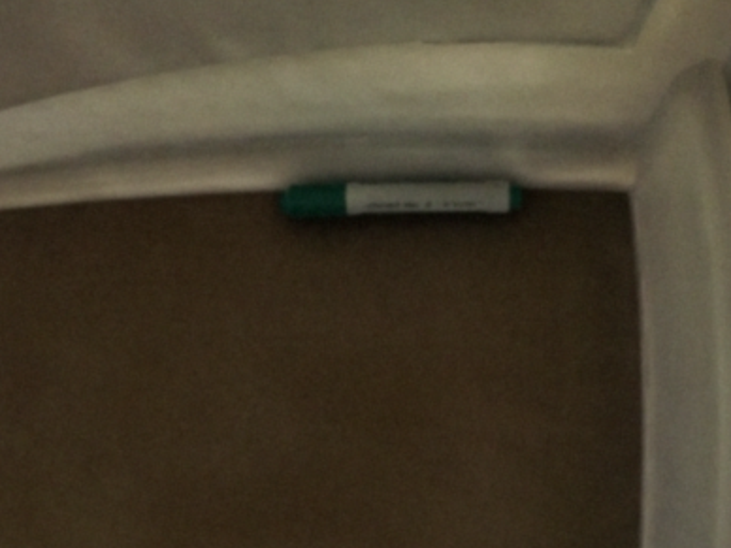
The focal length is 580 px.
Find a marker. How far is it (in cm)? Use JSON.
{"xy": [313, 198], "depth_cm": 28.8}
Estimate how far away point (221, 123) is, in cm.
27.8
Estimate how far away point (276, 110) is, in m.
0.266
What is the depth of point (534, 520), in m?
0.266
